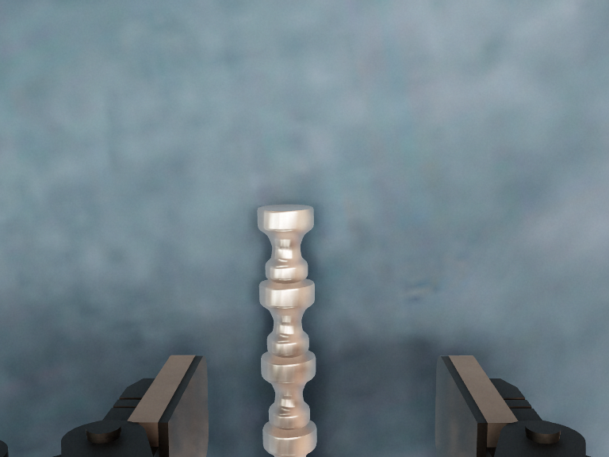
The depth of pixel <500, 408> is 12.2 cm.
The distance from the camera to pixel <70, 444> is 10.8 cm.
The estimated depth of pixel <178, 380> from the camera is 13.6 cm.
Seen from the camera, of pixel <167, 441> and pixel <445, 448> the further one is pixel <445, 448>.
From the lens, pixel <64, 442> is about 10.9 cm away.
